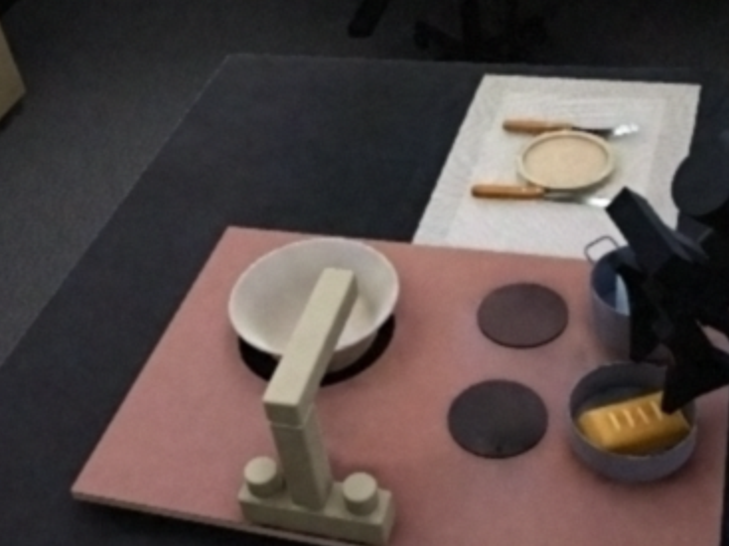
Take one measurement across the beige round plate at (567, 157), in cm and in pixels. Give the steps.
Real size ~ 12.9 cm
Edge pixels: (514, 161), (615, 161)
Size in the image = 615 - 514 = 101 px
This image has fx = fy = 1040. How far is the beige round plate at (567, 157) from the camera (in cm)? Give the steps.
Depth = focal length * real size / size in the image = 1040 * 12.9 / 101 = 132.8 cm
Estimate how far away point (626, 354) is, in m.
1.05
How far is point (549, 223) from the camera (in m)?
1.30
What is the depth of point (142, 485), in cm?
102.3
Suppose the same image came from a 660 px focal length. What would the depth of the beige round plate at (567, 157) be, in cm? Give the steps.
Depth = focal length * real size / size in the image = 660 * 12.9 / 101 = 84.3 cm
